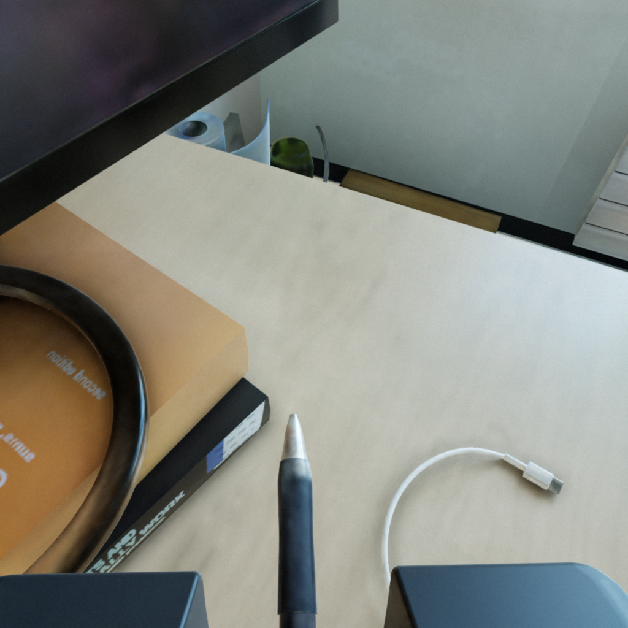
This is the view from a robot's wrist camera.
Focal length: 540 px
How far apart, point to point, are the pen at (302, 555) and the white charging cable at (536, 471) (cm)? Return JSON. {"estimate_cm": 21.1}
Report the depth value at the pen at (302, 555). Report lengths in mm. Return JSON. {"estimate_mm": 151}
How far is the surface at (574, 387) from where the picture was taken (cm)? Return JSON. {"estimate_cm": 35.7}
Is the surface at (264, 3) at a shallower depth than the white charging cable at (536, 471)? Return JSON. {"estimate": true}
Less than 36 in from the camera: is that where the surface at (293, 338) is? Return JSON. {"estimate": true}
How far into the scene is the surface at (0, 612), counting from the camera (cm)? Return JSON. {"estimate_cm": 4.3}
